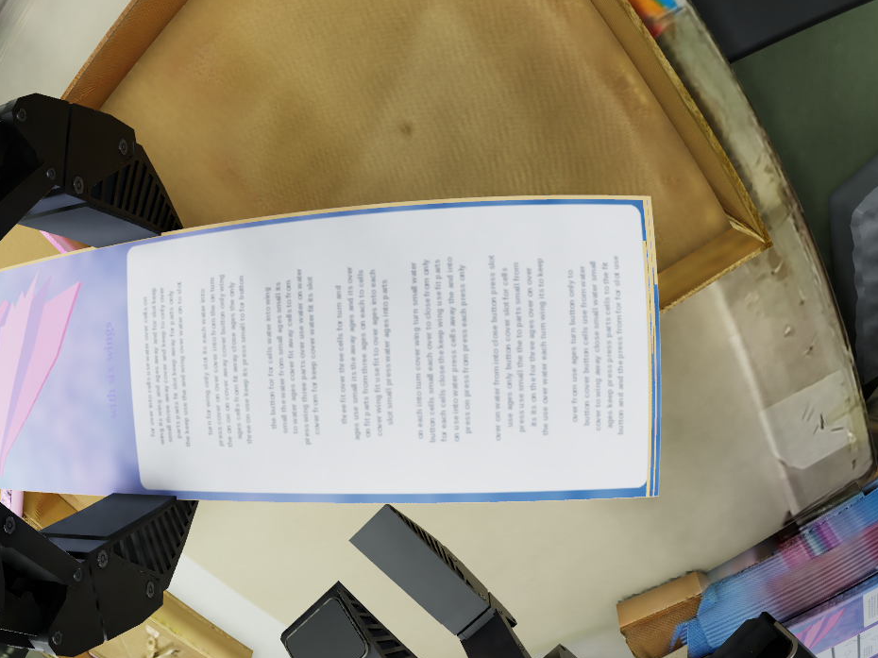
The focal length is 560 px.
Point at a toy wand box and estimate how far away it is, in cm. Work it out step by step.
Position in the image: (99, 365)
Edge pixels: (315, 209), (325, 503)
Size in the image = sqrt((325 - 315)^2 + (503 - 209)^2) = 294 px
Actual size ≈ 8.5 cm
Distance = focal length * actual size / size in the image = 560 * 8.5 / 294 = 16.2 cm
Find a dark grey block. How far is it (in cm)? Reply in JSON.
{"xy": [867, 279], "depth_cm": 90.6}
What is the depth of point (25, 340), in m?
0.172
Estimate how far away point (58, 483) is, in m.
0.176
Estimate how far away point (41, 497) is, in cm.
56.6
